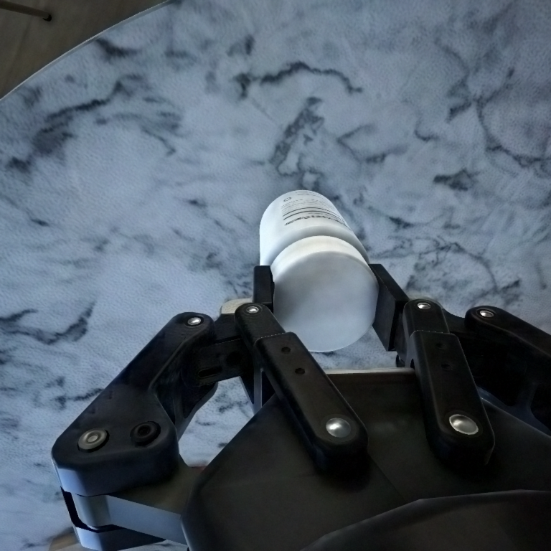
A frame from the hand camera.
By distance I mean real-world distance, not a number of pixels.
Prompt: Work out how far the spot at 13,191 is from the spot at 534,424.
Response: 30.9 centimetres

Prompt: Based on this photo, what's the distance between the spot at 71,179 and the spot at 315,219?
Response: 18.2 centimetres

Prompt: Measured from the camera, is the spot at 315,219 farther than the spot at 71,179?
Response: no

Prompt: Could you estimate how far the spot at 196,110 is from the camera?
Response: 24.7 centimetres

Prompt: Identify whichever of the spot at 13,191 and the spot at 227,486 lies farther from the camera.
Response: the spot at 13,191

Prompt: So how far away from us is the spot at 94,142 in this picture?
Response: 25.1 centimetres

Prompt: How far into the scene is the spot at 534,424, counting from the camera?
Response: 11.0 centimetres

